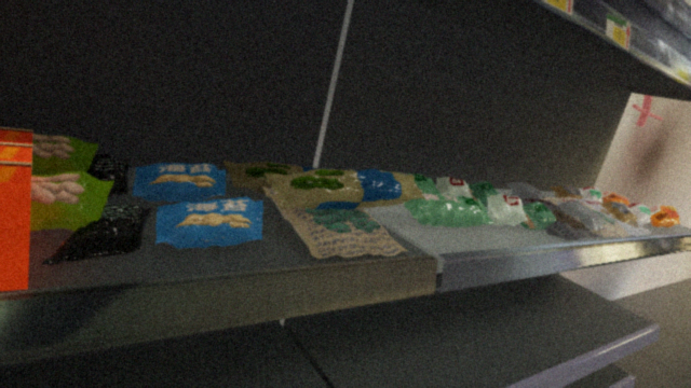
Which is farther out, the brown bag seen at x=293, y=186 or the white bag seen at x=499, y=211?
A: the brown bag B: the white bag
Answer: B
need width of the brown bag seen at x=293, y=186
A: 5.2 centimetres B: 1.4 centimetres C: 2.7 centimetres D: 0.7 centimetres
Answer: A
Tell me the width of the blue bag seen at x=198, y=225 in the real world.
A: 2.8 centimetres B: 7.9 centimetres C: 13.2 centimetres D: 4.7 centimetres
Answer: D
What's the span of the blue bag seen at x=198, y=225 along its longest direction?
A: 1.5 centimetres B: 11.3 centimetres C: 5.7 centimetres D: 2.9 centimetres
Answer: B
